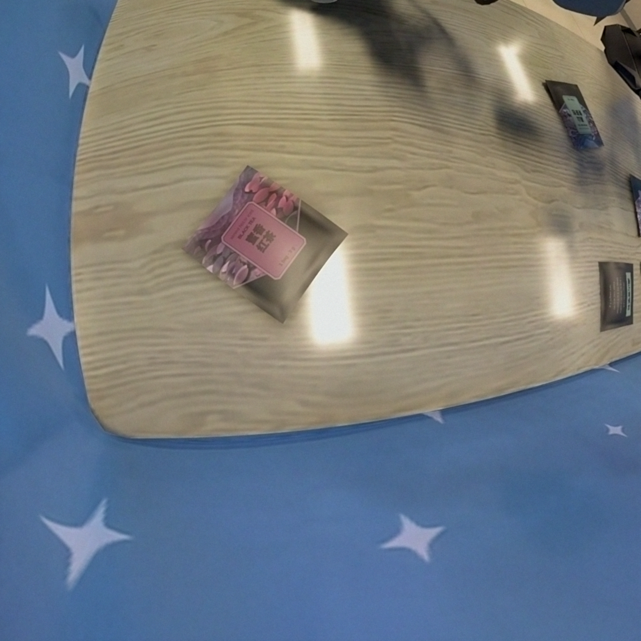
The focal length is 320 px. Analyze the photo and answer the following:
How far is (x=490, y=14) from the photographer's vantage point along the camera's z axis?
0.223m

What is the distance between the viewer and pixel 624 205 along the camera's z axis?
262mm

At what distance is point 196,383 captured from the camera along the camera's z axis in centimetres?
22.2

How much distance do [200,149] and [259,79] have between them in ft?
0.260

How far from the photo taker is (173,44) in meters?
0.194

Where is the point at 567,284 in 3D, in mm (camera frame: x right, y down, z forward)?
(248, -36, 254)

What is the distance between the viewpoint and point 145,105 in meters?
0.198

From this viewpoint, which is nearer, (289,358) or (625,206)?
(289,358)

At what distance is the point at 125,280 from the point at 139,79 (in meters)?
0.183

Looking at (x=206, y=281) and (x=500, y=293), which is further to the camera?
(x=500, y=293)

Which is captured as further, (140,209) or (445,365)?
(445,365)

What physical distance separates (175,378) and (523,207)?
331 millimetres

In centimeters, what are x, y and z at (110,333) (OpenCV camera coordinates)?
(-16.2, 1.0, 21.1)

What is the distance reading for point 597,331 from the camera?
26.5 centimetres

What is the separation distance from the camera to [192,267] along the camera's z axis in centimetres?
21.5

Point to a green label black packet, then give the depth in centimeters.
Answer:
[573, 112], 23.8 centimeters

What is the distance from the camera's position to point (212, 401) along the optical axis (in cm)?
22.4

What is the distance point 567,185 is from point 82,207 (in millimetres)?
462

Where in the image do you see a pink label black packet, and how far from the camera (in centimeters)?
[263, 223], 21.3 centimeters
